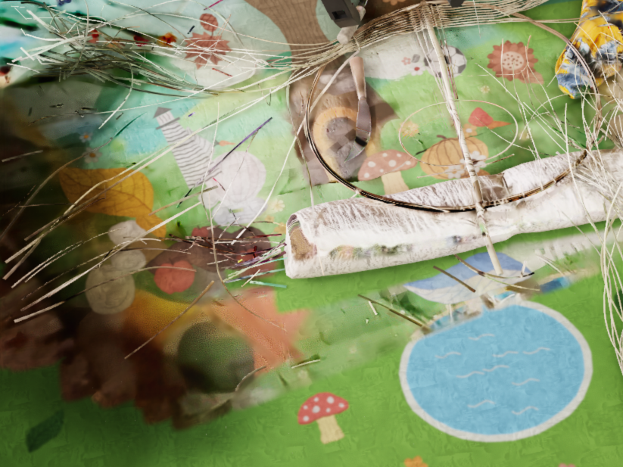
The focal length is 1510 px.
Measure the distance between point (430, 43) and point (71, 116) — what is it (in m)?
0.71

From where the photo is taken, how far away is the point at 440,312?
8.679ft

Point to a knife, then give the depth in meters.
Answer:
[356,62], 2.901 meters

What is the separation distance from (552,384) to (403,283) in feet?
1.05

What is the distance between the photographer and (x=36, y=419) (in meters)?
2.58

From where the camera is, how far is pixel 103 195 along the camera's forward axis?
2803mm

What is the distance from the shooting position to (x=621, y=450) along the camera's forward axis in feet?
8.19

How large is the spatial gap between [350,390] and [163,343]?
13.32 inches

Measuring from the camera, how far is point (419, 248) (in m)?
2.65

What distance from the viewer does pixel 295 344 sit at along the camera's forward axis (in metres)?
2.63

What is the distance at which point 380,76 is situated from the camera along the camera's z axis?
2.91 m

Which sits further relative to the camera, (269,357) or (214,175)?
(214,175)

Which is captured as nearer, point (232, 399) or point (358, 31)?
point (232, 399)

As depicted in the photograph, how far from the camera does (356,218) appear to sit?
2650 mm

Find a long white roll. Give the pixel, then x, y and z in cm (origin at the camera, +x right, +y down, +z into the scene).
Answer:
(380,237), at (12.0, 0.7, 263.4)

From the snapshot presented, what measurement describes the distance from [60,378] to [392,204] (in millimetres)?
652

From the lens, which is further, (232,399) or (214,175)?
(214,175)

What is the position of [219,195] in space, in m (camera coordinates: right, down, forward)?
(-0.169, -0.070, 2.791)

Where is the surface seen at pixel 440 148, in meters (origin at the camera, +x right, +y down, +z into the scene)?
(0.241, -0.158, 2.820)
